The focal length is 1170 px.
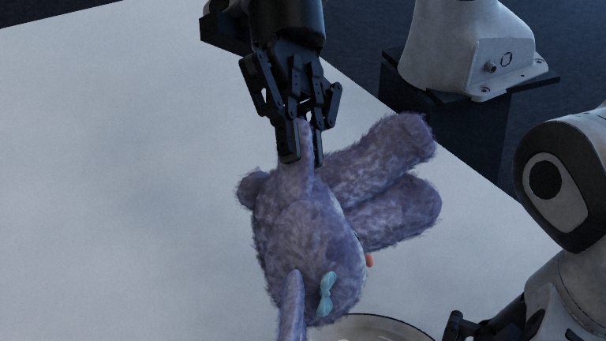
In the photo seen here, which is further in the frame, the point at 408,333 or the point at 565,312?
the point at 408,333

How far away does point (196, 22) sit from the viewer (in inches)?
72.34

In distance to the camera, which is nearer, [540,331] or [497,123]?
[540,331]

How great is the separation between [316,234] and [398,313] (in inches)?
10.92

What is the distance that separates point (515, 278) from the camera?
4.396 feet

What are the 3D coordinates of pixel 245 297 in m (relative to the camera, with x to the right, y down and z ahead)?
(-0.064, 0.140, 1.290)

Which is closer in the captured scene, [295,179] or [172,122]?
[295,179]

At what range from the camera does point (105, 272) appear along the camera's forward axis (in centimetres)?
131.4

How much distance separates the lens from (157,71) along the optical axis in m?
1.702

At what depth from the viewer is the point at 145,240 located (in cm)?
136.7

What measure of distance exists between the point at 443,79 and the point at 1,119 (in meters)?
0.610

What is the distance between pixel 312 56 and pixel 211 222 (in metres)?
0.310

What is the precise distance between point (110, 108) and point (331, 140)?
309mm

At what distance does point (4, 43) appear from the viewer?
68.91 inches

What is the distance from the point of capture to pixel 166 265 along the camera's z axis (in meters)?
1.330

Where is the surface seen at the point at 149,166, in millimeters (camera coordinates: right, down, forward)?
(-196, -5, 1495)

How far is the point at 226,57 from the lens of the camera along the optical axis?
174.7 centimetres

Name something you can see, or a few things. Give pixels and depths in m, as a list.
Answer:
- purple rabbit doll (355,213): 1.184 m
